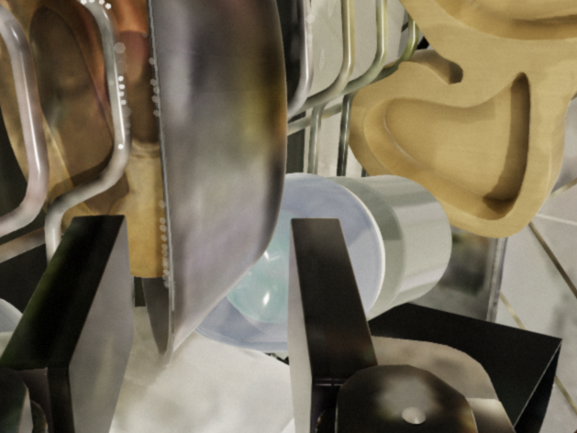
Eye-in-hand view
> how far away is point [32, 24] from the camera in this shot
A: 66mm B: 117mm C: 37mm D: 208mm
D
> How far does the camera sit from the metallic dish located at [235, 146]?
A: 393mm B: 244mm C: 94mm D: 152mm
D
> Along the viewing direction, how far away is point [423, 23]?
A: 193mm B: 326mm C: 549mm
B
> Say the depth of point [99, 298].
A: 89mm B: 191mm C: 407mm D: 42mm
A
> Check whether the distance from the camera to point [517, 288] is below 990mm.
A: No B: Yes
B
> How far is the metallic dish located at [235, 146] from point [517, 288]?
A: 645mm B: 995mm C: 271mm D: 418mm
D
